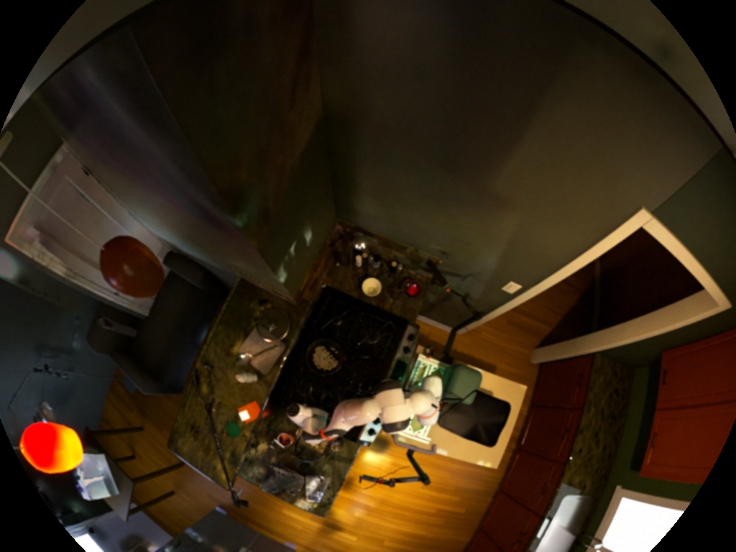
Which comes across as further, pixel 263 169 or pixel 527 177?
pixel 527 177

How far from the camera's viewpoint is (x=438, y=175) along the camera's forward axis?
933mm

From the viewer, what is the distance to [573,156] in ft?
1.913

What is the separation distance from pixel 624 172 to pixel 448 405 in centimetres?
146.5

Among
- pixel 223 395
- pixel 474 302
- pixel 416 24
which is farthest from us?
pixel 474 302

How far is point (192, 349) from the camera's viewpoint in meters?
2.165

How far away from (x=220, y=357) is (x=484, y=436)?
5.069 feet

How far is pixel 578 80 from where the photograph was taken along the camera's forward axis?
39.1 centimetres

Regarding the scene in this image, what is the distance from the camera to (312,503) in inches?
46.57

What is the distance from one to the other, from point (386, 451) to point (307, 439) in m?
1.446

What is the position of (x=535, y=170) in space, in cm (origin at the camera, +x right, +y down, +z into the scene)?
(53.1, -33.5, 70.7)

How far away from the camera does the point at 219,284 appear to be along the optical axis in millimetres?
2337

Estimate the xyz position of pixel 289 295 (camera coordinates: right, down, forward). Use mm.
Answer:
(-402, 97, 1349)

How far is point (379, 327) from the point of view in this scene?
5.236 ft

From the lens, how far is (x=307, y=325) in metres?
1.581

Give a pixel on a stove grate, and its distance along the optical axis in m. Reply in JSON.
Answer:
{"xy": [336, 338], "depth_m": 1.512}

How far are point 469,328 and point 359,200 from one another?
1.558 meters

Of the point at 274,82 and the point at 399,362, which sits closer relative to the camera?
the point at 274,82
